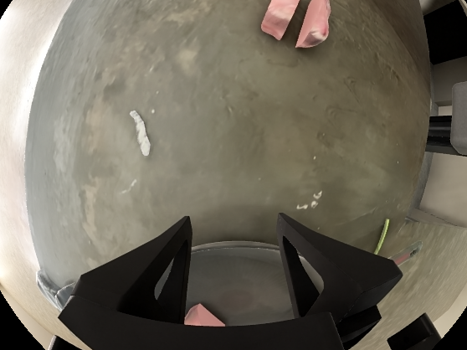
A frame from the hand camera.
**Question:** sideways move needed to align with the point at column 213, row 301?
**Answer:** Left by 3.1 centimetres

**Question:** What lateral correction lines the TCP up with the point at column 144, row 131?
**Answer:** Left by 9.8 centimetres

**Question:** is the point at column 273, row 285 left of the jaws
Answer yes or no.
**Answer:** No

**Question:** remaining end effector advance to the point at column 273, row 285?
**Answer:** About 4.7 centimetres

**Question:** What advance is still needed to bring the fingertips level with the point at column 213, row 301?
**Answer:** About 4.0 centimetres

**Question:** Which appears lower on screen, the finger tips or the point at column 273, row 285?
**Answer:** The point at column 273, row 285

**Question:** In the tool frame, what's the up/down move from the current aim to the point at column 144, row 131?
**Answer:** Up by 3.4 centimetres

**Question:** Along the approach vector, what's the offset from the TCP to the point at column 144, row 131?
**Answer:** About 10.9 centimetres

